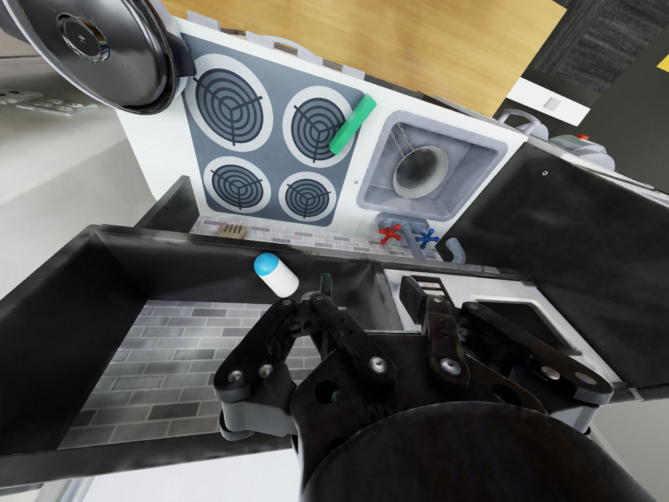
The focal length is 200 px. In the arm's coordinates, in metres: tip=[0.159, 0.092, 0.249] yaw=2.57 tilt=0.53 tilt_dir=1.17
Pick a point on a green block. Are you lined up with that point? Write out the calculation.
Green block: at (363, 113)
Where the gripper would land: (334, 156)
Offset right in the image ≈ 0.037 m
Offset up in the image ≈ 0.072 m
Image right, in the arm's axes = (cos(yaw), sin(yaw)) = (cos(2.57), sin(2.57)) = (-0.841, 0.541)
Image up, in the arm's axes = (-sin(yaw), cos(yaw)) = (-0.541, -0.841)
Move = offset right × image right + offset up × image up = 0.037 × (-0.841, 0.541) + 0.072 × (-0.541, -0.841) = (-0.070, -0.041) m
New position = tip + move = (0.159, 0.092) + (-0.070, -0.041) = (0.089, 0.051) m
Length of the move = √((-0.070)² + (-0.041)²) = 0.081 m
Lined up (within 0.02 m)? 0.081 ≥ 0.02, so no
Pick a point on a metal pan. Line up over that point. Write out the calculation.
Metal pan: at (410, 183)
Where the gripper would land: (334, 156)
Offset right in the image ≈ 0.197 m
Offset up in the image ≈ -0.091 m
Image right, in the arm's axes = (cos(yaw), sin(yaw)) = (cos(2.57), sin(2.57)) = (-0.841, 0.541)
Image up, in the arm's axes = (-sin(yaw), cos(yaw)) = (-0.541, -0.841)
Move = offset right × image right + offset up × image up = 0.197 × (-0.841, 0.541) + (-0.091) × (-0.541, -0.841) = (-0.116, 0.183) m
New position = tip + move = (0.159, 0.092) + (-0.116, 0.183) = (0.043, 0.275) m
Length of the move = √((-0.116)² + 0.183²) = 0.217 m
Lined up to begin with (within 0.02 m)? 0.217 ≥ 0.02, so no
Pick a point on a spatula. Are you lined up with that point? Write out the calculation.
Spatula: at (243, 228)
Where the gripper would land: (334, 156)
Offset right in the image ≈ -0.186 m
Offset up in the image ≈ -0.133 m
Image right, in the arm's axes = (cos(yaw), sin(yaw)) = (cos(2.57), sin(2.57)) = (-0.841, 0.541)
Image up, in the arm's axes = (-sin(yaw), cos(yaw)) = (-0.541, -0.841)
Move = offset right × image right + offset up × image up = -0.186 × (-0.841, 0.541) + (-0.133) × (-0.541, -0.841) = (0.228, 0.011) m
New position = tip + move = (0.159, 0.092) + (0.228, 0.011) = (0.387, 0.103) m
Length of the move = √(0.228² + 0.011²) = 0.228 m
Lined up (within 0.02 m)? 0.228 ≥ 0.02, so no
